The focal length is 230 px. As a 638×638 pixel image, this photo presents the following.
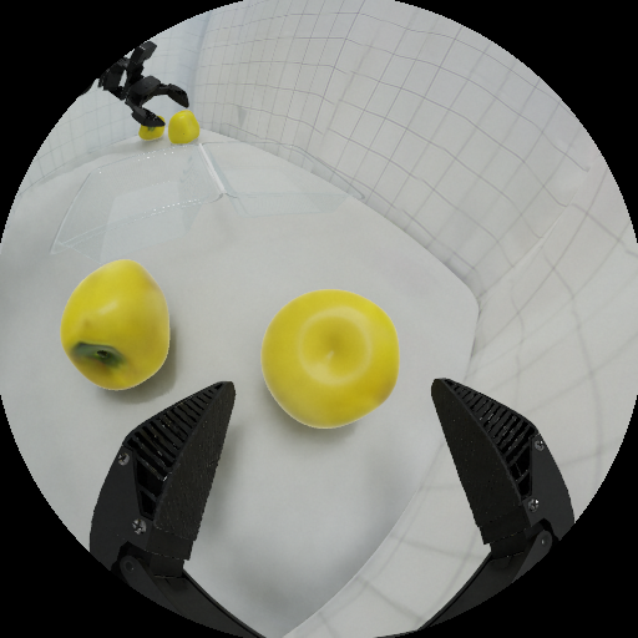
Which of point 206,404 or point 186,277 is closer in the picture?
point 206,404

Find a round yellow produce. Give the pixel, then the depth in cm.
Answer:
[323, 373], 9.4 cm

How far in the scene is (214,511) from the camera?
0.309 ft

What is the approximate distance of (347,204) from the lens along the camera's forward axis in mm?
330

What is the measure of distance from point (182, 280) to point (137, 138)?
68.3 centimetres

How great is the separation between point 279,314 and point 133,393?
0.409 ft

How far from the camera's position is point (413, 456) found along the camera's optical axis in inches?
5.85

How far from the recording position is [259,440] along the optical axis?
0.426ft

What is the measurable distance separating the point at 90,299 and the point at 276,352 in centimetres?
10.0

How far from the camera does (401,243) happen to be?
312 mm

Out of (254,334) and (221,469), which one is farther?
(254,334)

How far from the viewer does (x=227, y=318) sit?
0.559ft

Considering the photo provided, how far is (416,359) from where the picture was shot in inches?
7.96

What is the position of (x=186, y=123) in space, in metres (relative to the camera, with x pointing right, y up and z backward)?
(-0.300, 0.441, -0.310)

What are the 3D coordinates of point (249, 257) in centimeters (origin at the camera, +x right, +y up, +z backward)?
(-6.9, 6.1, -21.1)

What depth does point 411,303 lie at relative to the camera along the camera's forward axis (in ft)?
0.799

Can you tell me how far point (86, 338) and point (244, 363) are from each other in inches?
4.27

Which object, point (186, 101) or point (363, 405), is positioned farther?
point (186, 101)
